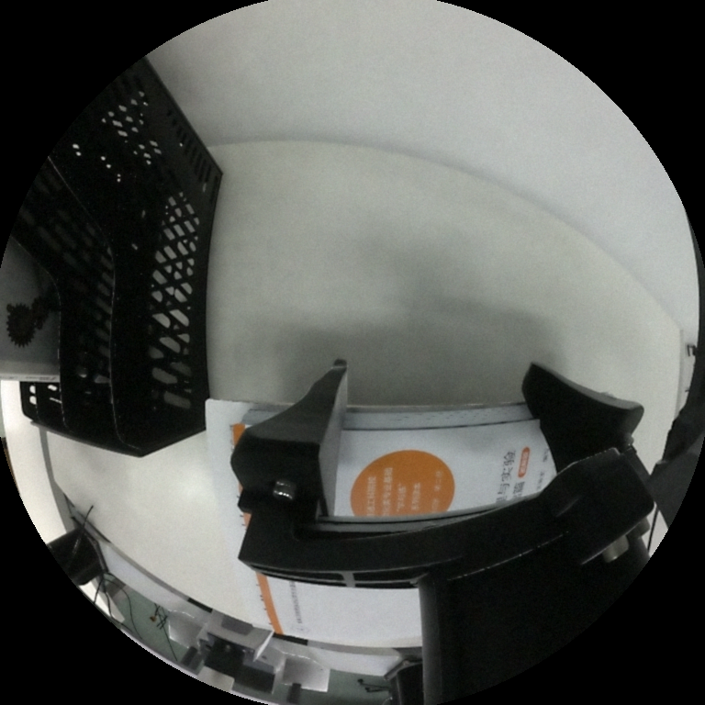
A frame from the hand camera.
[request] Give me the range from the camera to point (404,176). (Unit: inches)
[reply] 7.5 inches
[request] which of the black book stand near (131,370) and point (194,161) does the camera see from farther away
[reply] point (194,161)
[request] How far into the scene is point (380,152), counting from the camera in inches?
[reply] 7.6 inches
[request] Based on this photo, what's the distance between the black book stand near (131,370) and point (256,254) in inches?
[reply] 5.3 inches
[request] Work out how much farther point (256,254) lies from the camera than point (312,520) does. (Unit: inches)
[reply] 5.3 inches
